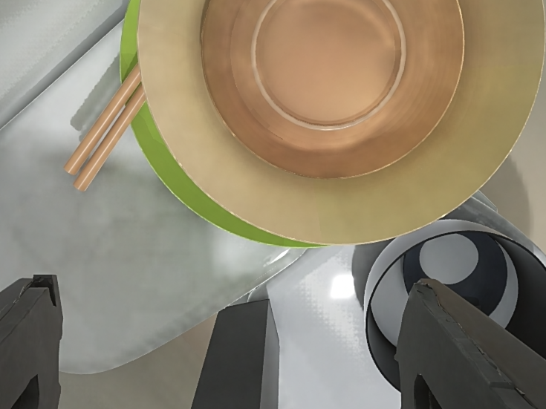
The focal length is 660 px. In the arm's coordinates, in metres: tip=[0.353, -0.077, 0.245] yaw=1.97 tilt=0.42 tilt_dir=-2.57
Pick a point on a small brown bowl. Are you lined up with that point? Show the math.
Small brown bowl: at (383, 58)
Going straight down, the gripper lands at: (272, 137)
Offset right in the image ≈ 0.057 m
Offset up in the image ≈ 0.042 m
Image right, in the arm's axes = (cos(yaw), sin(yaw)) = (cos(1.97), sin(1.97)) = (-0.389, 0.921)
Image up, in the arm's axes = (-sin(yaw), cos(yaw)) = (-0.921, -0.389)
Move = offset right * image right + offset up * image up = 0.057 * (-0.389, 0.921) + 0.042 * (-0.921, -0.389) = (-0.061, 0.036) m
Target = tip + move = (0.353, -0.077) + (-0.061, 0.036) = (0.292, -0.041) m
Length of the move = sqrt((-0.061)^2 + 0.036^2) = 0.071 m
Lined up (within 0.02 m)? 0.071 >= 0.02, so no
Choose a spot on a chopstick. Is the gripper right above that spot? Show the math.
Chopstick: at (113, 106)
Going straight down, the gripper lands at: (272, 137)
Offset right in the image ≈ -0.084 m
Offset up in the image ≈ 0.013 m
Image right, in the arm's axes = (cos(yaw), sin(yaw)) = (cos(1.97), sin(1.97)) = (-0.389, 0.921)
Image up, in the arm's axes = (-sin(yaw), cos(yaw)) = (-0.921, -0.389)
Move = offset right * image right + offset up * image up = -0.084 * (-0.389, 0.921) + 0.013 * (-0.921, -0.389) = (0.021, -0.082) m
Target = tip + move = (0.353, -0.077) + (0.021, -0.082) = (0.374, -0.159) m
Length of the move = sqrt(0.021^2 + (-0.082)^2) = 0.085 m
Lined up (within 0.02 m)? 0.085 >= 0.02, so no
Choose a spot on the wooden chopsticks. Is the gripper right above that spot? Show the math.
Wooden chopsticks: at (137, 99)
Going straight down, the gripper lands at: (272, 137)
Offset right in the image ≈ -0.071 m
Offset up in the image ≈ 0.017 m
Image right, in the arm's axes = (cos(yaw), sin(yaw)) = (cos(1.97), sin(1.97)) = (-0.389, 0.921)
Image up, in the arm's axes = (-sin(yaw), cos(yaw)) = (-0.921, -0.389)
Move = offset right * image right + offset up * image up = -0.071 * (-0.389, 0.921) + 0.017 * (-0.921, -0.389) = (0.012, -0.072) m
Target = tip + move = (0.353, -0.077) + (0.012, -0.072) = (0.365, -0.149) m
Length of the move = sqrt(0.012^2 + (-0.072)^2) = 0.073 m
Lined up (within 0.02 m)? 0.073 >= 0.02, so no
